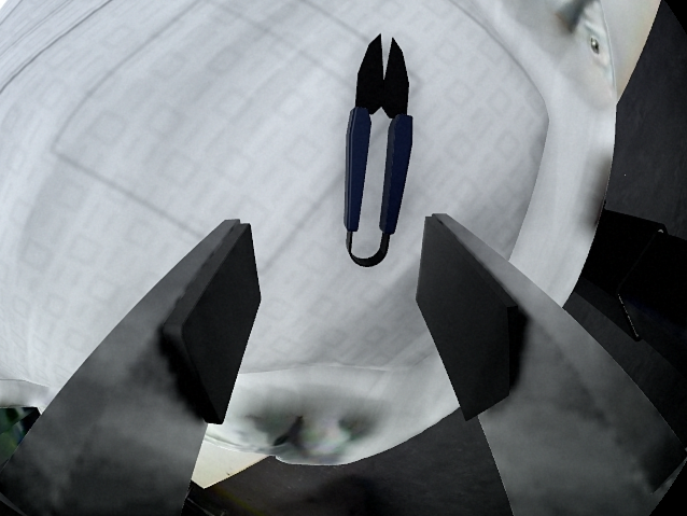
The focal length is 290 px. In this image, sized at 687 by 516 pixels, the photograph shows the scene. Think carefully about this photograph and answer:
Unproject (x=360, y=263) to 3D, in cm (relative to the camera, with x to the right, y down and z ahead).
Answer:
(0.8, 0.2, 13.5)

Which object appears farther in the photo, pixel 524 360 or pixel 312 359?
pixel 312 359

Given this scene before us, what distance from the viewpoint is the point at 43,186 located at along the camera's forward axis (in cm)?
8.3

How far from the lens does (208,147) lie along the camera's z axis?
112mm

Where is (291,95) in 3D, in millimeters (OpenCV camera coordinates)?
(-22, -71, 114)

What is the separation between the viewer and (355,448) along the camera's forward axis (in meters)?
0.211

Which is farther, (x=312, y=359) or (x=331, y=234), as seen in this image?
(x=312, y=359)

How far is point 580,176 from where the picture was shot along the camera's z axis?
14.0 cm

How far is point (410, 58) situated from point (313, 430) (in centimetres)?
24.1

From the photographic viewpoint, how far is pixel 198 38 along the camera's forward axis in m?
0.096

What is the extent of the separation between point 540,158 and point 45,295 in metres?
0.281

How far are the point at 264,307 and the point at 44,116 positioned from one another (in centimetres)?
15.2

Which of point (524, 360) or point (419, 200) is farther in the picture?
point (419, 200)

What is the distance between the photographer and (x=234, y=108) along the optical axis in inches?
4.32

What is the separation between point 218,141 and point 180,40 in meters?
0.056

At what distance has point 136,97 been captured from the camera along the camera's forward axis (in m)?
0.092

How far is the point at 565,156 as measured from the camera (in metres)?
0.137
